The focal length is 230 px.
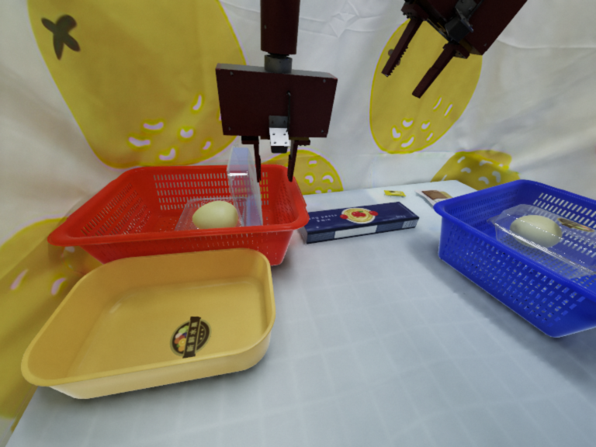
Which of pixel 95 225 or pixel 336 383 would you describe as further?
pixel 95 225

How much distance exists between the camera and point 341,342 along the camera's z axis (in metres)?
0.306

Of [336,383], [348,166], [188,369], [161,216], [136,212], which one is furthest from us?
[348,166]

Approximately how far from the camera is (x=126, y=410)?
23.7 centimetres

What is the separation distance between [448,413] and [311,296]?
0.672ft

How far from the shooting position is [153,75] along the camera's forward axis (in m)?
0.401

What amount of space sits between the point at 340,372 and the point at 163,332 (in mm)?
235

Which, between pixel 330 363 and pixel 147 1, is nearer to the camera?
pixel 330 363

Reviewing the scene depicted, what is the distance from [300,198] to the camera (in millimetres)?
405

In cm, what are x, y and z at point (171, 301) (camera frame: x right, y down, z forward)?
(-19.1, 11.7, 34.2)

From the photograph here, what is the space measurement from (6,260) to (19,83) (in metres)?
0.200

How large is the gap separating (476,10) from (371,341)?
48.1cm

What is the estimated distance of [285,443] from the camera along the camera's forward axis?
0.728 feet

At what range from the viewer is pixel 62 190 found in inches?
12.67

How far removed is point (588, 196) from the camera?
51.0cm

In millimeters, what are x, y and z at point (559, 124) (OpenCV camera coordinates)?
(611, -231, 529)

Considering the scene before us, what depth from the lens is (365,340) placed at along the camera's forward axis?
0.311 metres
